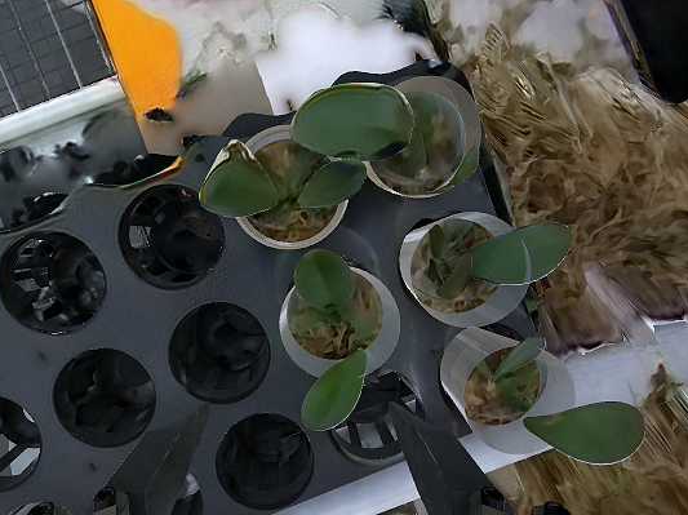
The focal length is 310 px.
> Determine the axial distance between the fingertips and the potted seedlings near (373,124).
6 cm
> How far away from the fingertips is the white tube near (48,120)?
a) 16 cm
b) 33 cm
b)
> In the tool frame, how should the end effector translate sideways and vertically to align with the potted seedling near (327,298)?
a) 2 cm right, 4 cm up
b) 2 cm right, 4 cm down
a)
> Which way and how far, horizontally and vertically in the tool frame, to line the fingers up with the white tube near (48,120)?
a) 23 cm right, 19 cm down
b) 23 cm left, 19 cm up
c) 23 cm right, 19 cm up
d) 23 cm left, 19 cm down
b)
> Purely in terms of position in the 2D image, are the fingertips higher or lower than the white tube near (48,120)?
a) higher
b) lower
b)
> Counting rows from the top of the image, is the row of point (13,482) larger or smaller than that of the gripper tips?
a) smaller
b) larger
b)
